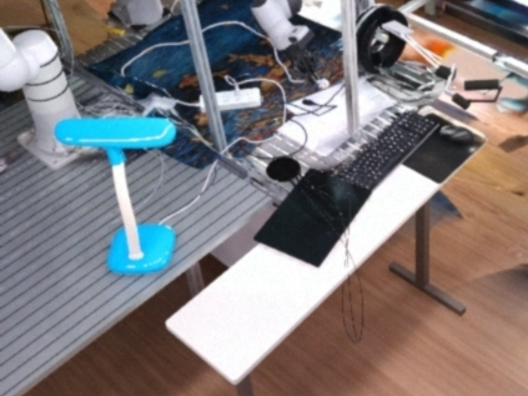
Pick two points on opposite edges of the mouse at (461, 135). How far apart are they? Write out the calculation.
Actual span ≈ 11.1 cm
Opposite edges: (439, 132), (474, 137)
Apparent span = √((474 − 439)² + (137 − 132)²) = 35 px
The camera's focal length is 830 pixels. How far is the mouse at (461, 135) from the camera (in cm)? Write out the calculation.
Distance from the camera = focal length × actual span ÷ apparent span = 830 × 11.1 ÷ 35 = 263.2 cm
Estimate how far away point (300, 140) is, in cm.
269.9
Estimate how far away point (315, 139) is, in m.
2.70
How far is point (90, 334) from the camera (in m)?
2.07
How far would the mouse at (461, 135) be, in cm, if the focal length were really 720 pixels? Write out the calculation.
Distance from the camera = focal length × actual span ÷ apparent span = 720 × 11.1 ÷ 35 = 228.3 cm
